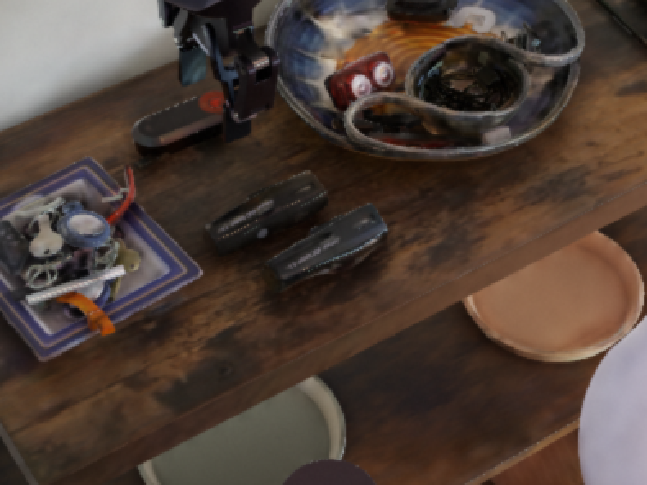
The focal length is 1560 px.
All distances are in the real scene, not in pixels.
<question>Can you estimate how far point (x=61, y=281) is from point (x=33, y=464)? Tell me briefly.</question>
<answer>Looks like 0.5 feet.</answer>
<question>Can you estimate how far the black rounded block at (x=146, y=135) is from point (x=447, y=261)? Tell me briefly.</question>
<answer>Looks like 0.9 feet.</answer>
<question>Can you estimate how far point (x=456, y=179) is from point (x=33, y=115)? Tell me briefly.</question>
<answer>Looks like 1.2 feet.</answer>
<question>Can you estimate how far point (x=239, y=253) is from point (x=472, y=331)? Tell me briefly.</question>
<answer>Looks like 1.5 feet.</answer>
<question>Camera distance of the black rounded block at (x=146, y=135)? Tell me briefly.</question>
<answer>Close to 4.3 feet.</answer>
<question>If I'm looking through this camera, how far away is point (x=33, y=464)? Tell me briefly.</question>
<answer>3.6 feet from the camera.</answer>
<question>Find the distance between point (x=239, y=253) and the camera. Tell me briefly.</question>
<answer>Roughly 4.1 feet from the viewpoint.</answer>
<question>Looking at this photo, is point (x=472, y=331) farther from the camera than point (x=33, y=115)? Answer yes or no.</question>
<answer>Yes.</answer>
